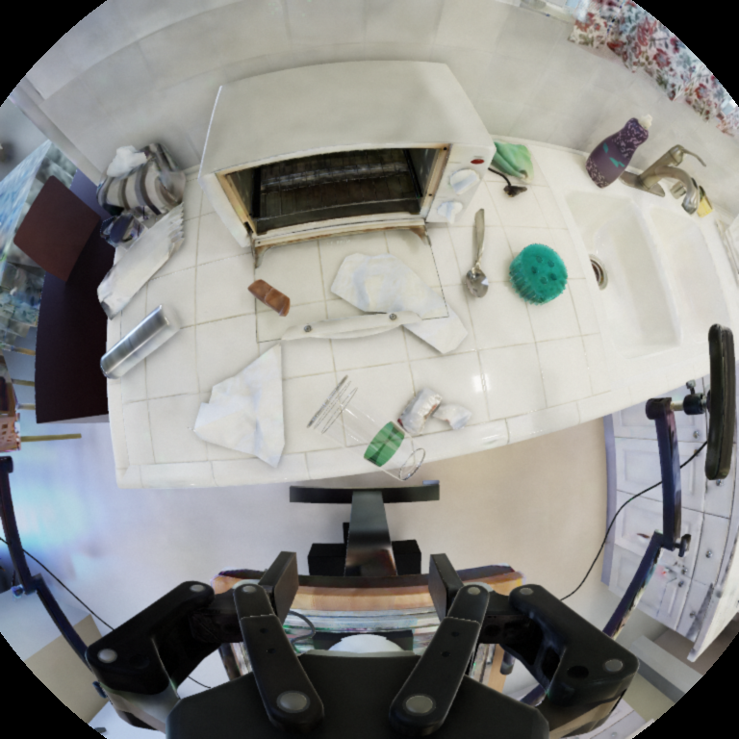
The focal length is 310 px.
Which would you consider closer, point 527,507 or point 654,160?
point 654,160

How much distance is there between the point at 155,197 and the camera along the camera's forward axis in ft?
1.410

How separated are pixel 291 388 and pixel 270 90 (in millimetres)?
444

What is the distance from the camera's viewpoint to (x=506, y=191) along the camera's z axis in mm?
502

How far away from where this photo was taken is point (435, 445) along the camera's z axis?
0.447 m

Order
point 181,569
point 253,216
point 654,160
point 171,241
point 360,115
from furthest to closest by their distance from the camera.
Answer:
point 181,569 → point 654,160 → point 171,241 → point 253,216 → point 360,115

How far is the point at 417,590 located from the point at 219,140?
0.757 metres

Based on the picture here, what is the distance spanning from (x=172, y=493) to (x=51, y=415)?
31.23 inches

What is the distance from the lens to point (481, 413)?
45.7 cm

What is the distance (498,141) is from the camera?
50.8 cm

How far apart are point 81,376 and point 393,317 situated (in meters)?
0.932

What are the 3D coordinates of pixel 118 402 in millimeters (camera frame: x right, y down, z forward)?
(-452, 60, 435)

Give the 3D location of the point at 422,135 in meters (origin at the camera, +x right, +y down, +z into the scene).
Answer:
(0.063, -0.275, 0.291)

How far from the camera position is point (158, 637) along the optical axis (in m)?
0.051

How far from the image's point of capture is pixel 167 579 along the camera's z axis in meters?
1.200

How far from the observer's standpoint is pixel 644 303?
0.615m

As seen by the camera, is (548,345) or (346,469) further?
(548,345)
